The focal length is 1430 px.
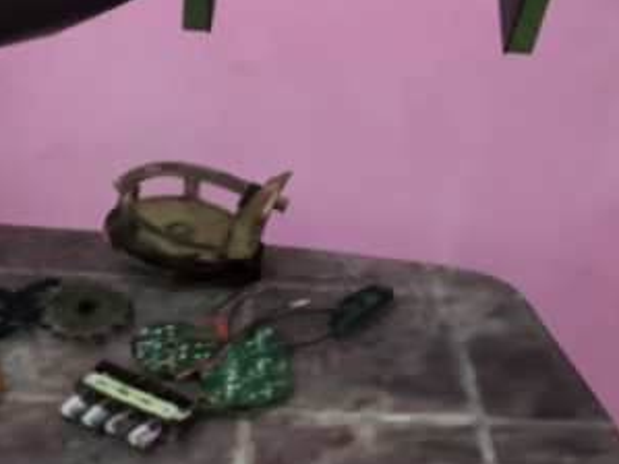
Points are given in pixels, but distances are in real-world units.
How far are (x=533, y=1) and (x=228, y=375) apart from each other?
0.531 meters

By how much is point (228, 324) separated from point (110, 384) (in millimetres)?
101

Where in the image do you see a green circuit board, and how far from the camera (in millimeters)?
[230,371], 907 millimeters

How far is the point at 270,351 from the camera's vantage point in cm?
92.9

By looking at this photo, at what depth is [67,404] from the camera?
2.815 ft

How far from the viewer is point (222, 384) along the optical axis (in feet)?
2.939

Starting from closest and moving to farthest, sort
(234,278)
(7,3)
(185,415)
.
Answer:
(7,3)
(185,415)
(234,278)

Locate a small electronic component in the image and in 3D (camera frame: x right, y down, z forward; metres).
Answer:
(143, 409), at (-0.099, 0.106, 0.856)

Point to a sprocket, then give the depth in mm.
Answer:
(104, 320), 942 mm

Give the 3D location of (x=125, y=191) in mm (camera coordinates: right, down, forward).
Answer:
(-128, -28, 999)

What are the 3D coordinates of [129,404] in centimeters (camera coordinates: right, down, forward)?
(-10.8, 10.4, 85.9)

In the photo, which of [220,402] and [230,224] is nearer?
[220,402]

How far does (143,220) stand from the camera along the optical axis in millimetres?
992

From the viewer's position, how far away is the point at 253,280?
3.260 ft

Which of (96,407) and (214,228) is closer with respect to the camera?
(96,407)

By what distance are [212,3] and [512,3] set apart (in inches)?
3.45

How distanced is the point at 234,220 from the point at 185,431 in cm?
19.5

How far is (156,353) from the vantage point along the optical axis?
91.4cm

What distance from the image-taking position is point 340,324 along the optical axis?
951 mm

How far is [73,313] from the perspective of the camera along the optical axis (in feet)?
3.099
